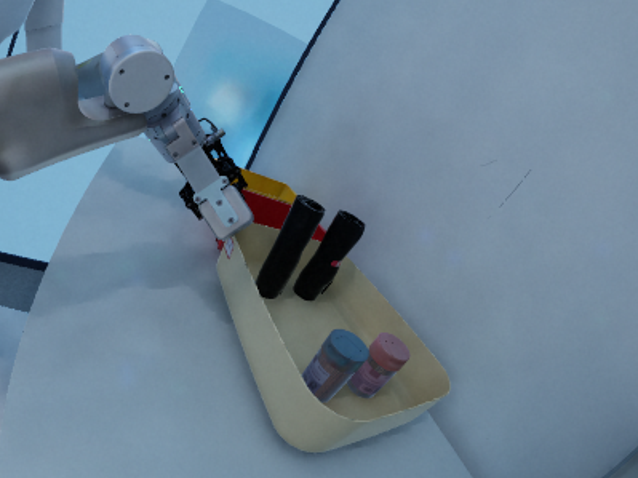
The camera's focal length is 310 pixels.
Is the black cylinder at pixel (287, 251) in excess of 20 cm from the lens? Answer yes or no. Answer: yes
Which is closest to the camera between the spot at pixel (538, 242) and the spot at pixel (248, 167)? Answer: the spot at pixel (538, 242)
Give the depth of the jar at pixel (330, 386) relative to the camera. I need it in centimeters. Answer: roughly 31.2 cm
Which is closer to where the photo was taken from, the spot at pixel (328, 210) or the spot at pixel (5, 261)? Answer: the spot at pixel (328, 210)
